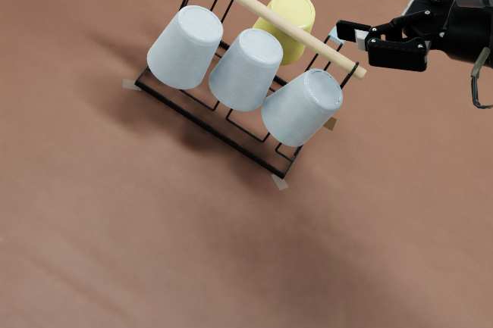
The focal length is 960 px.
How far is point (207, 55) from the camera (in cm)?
112.7
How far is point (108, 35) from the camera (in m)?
1.273
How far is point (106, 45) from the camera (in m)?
1.263
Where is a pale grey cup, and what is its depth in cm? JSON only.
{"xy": [190, 51], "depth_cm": 111.4}
